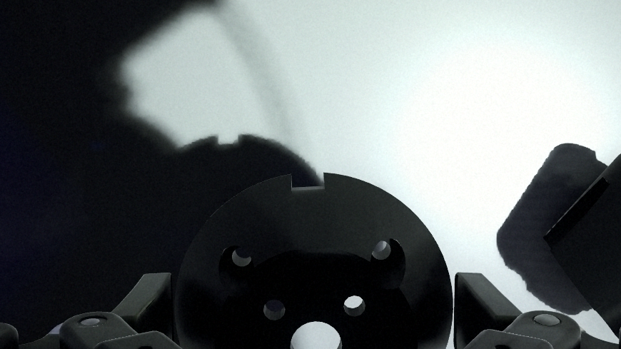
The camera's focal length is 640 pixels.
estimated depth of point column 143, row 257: 24.5 cm
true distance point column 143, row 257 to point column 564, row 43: 17.6 cm
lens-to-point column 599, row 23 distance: 23.6 cm
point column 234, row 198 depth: 16.5 cm
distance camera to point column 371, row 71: 23.7 cm
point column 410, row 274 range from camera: 15.1 cm
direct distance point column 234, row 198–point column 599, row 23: 15.6 cm
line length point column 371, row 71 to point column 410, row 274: 10.6 cm
